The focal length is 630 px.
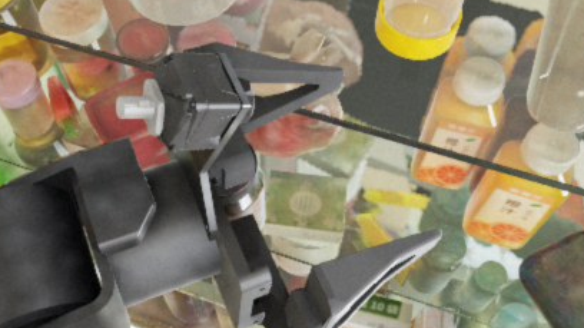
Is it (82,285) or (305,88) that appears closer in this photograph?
(82,285)

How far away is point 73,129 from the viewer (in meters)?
0.666

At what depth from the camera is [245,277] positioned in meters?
0.249

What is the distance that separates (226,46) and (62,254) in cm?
12.6

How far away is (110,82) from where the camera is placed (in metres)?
0.680

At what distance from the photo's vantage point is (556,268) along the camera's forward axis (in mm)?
598

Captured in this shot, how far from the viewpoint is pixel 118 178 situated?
264 mm

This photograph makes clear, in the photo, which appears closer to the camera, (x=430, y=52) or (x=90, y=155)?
(x=90, y=155)

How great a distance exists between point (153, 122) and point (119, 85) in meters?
0.412

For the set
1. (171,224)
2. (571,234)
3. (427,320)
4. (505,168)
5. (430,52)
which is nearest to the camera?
(171,224)

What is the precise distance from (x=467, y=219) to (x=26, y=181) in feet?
1.495

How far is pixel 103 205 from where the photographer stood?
25.4 centimetres

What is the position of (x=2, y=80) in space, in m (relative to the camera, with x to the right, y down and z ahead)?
(-0.294, -0.084, 0.624)

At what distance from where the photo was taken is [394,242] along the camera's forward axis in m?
0.279

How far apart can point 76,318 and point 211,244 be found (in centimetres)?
6.2

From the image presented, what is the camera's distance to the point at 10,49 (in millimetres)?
664

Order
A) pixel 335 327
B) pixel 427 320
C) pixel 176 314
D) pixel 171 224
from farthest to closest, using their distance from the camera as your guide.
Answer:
1. pixel 176 314
2. pixel 427 320
3. pixel 335 327
4. pixel 171 224

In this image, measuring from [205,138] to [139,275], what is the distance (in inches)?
3.13

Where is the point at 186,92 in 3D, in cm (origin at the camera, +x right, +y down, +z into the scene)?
(-3.4, -2.3, 20.0)

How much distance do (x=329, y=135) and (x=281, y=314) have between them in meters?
0.355

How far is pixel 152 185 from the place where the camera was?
0.271m

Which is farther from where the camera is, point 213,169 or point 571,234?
point 571,234

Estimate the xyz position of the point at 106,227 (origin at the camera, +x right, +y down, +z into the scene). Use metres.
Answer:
(-0.075, 0.025, 0.250)
